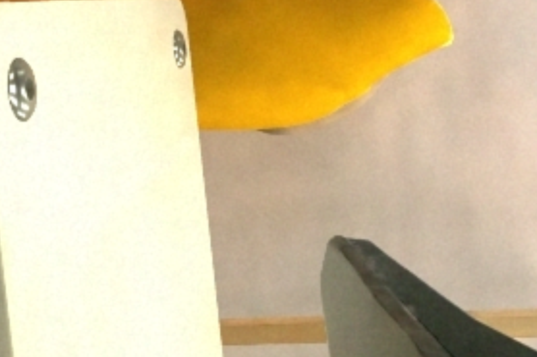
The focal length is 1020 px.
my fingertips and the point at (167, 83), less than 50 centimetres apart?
yes
